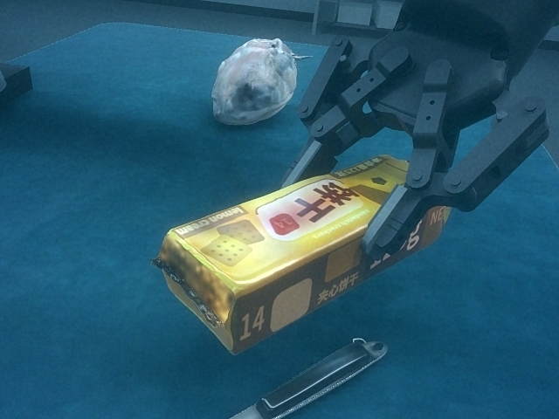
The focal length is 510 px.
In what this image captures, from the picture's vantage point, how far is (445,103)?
25.5cm

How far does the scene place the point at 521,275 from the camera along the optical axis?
0.37 m

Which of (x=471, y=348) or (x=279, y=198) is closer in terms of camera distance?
(x=279, y=198)

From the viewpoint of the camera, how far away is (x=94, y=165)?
17.86 inches

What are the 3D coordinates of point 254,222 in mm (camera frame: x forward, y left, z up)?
(250, 12, -6)

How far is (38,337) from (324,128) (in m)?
0.20

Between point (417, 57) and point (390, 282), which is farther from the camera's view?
point (390, 282)

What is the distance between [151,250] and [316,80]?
162 millimetres

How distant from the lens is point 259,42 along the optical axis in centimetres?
54.9

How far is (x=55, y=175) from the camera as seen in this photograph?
0.43 meters

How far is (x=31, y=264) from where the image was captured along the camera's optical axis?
1.085 ft

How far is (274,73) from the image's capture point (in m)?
0.52

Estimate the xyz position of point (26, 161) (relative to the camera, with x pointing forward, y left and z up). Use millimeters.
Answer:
(448, 223, 42)

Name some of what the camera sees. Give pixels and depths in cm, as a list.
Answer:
- yellow snack packet [244, 278]: 21.1 cm
- silver ladle [270, 402]: 24.2 cm

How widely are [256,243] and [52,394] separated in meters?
0.13

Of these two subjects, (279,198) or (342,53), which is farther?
(342,53)

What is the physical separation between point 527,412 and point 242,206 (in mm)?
184

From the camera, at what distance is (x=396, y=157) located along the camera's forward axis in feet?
1.73
